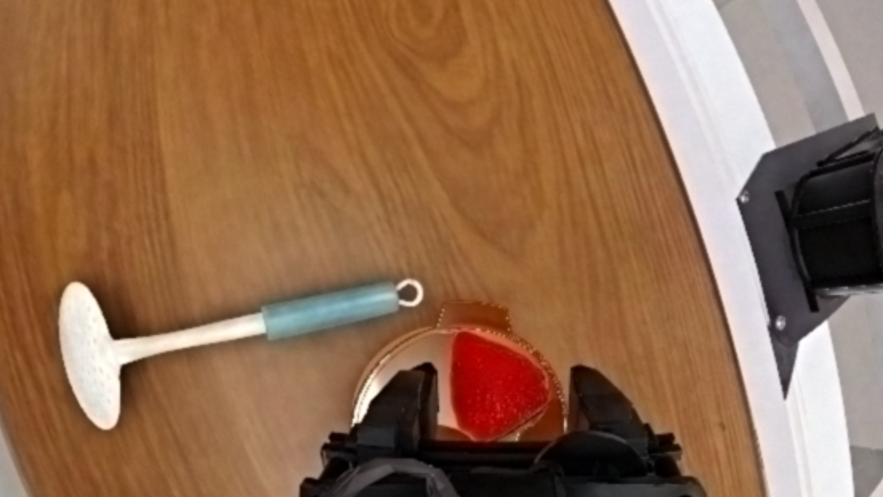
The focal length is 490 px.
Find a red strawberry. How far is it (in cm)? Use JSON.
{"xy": [507, 395], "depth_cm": 16.3}
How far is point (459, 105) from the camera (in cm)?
23.5
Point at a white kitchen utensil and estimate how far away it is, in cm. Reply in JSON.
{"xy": [96, 369], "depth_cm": 12.9}
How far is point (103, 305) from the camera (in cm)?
15.8
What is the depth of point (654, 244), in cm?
26.0
